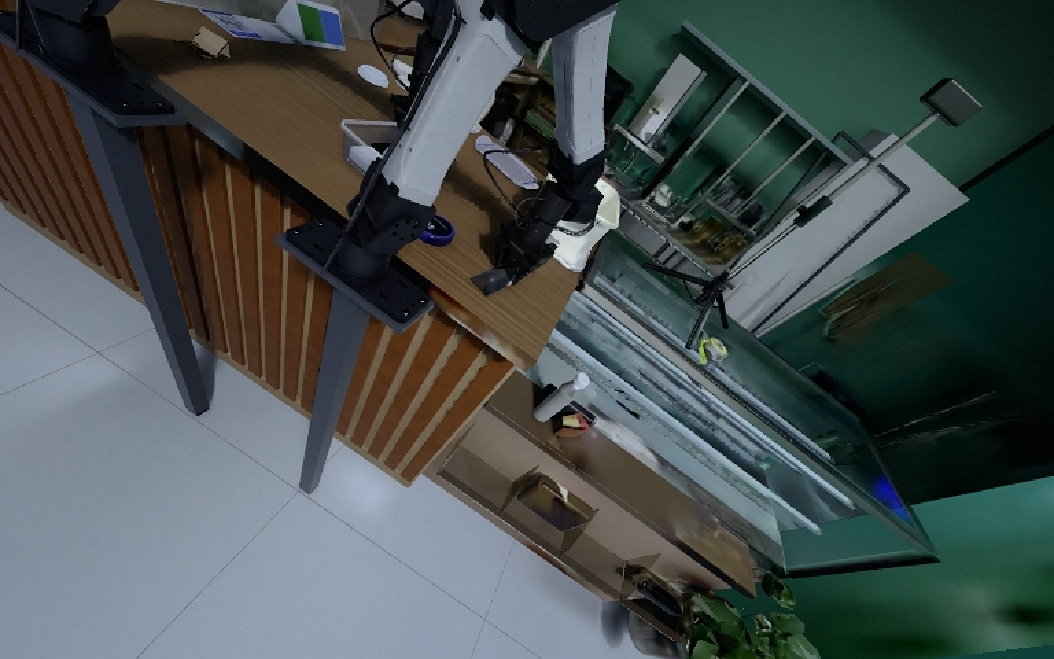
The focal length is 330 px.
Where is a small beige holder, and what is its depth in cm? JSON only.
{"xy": [203, 41], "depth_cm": 62.9}
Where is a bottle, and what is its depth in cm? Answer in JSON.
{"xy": [553, 407], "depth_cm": 89.3}
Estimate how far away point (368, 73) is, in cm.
91.6
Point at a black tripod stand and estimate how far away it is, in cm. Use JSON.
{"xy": [951, 106], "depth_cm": 60.3}
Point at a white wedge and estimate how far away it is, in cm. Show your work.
Position in the image: (302, 25)
Edges: (307, 45), (318, 4)
Span in pixels = √((318 - 307)² + (45 - 4)²) = 42 px
Physical span ≈ 10.9 cm
Distance = focal length × physical span / span in pixels = 330 × 10.9 / 42 = 85.6 cm
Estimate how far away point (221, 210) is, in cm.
77.1
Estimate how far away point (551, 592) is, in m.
1.340
